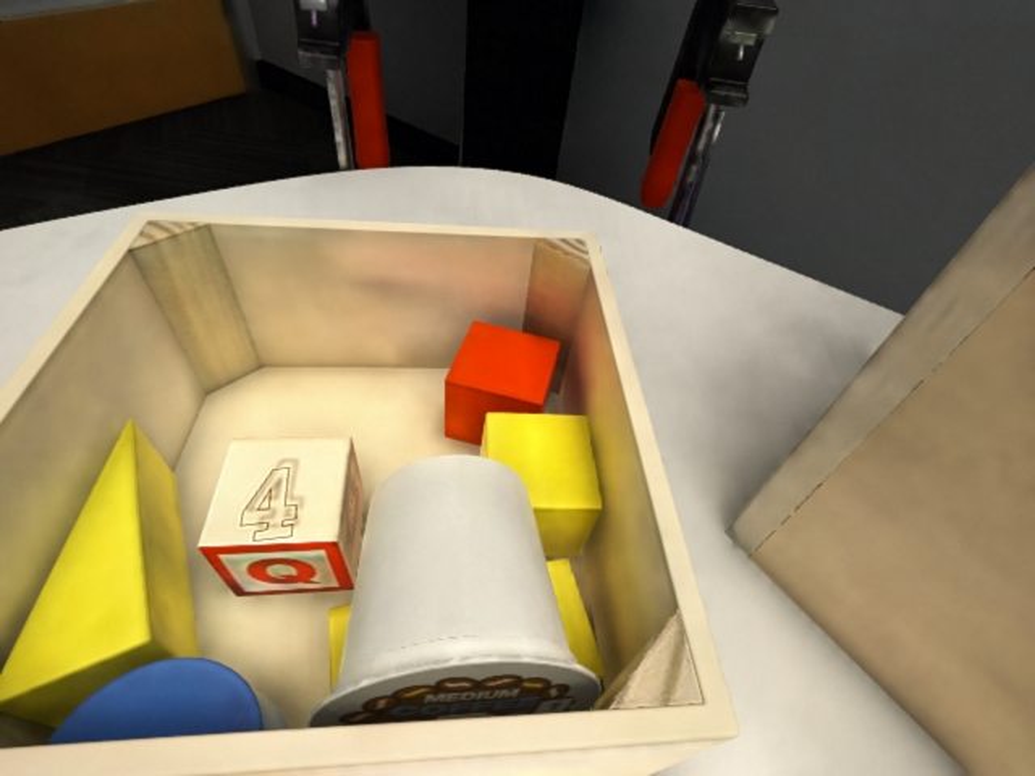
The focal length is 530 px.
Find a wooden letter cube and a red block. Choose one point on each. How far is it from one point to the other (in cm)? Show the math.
Wooden letter cube: pixel (291, 545), depth ≈ 11.8 cm
Red block: pixel (528, 361), depth ≈ 16.4 cm
Offset across the image ≈ 6.9 cm
Depth offset = 16.4 − 11.8 = 4.6 cm
Distance = √(offset across the image² + depth offset²) = √(6.9² + 4.6²) = 8.3 cm
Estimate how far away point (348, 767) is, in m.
0.07
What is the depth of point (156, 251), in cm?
14.0
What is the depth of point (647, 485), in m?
0.10
